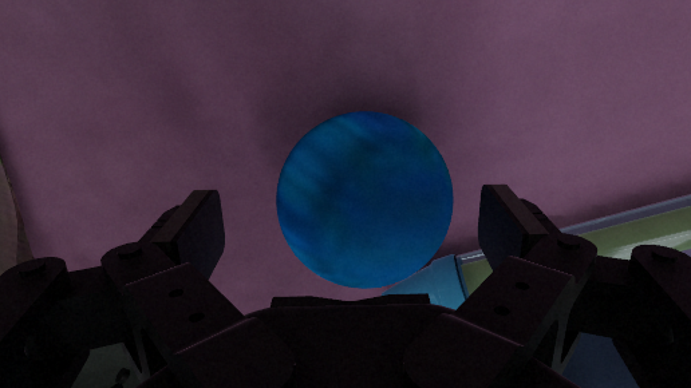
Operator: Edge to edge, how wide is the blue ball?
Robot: Approximately 59 mm.
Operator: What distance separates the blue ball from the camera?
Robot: Somewhere near 137 mm.
